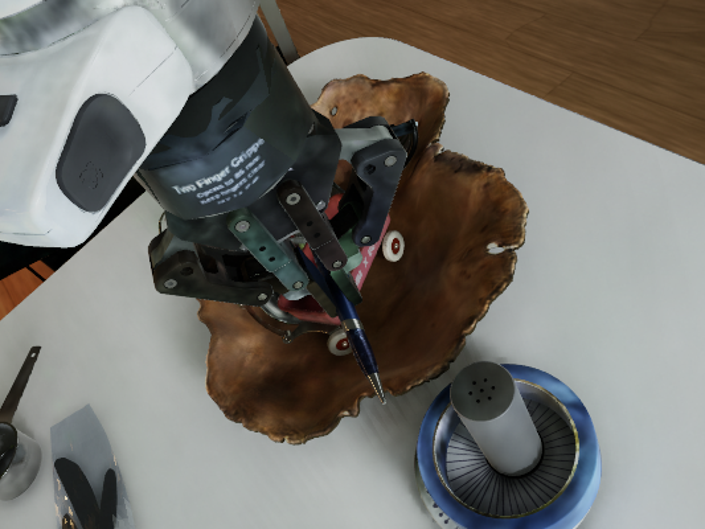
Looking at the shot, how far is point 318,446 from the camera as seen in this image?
1.442 feet

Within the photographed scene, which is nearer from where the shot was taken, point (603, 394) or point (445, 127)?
point (603, 394)

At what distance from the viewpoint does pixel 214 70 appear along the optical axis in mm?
209

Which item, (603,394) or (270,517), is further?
(270,517)

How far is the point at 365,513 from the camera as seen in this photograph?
0.40m

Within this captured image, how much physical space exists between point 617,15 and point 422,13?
52.9 cm

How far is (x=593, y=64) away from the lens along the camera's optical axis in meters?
1.55

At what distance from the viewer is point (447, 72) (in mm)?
597

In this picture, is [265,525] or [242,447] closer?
[265,525]

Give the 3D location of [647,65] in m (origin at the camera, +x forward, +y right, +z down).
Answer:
(1.494, 0.644, -0.435)

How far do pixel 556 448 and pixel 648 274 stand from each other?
0.13 m

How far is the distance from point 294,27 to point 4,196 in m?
2.06

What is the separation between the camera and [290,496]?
427 millimetres

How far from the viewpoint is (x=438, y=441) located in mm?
382

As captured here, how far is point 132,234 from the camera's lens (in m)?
0.64

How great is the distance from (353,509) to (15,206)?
29.5cm

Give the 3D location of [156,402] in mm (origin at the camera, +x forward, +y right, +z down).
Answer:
(510, -148, 104)

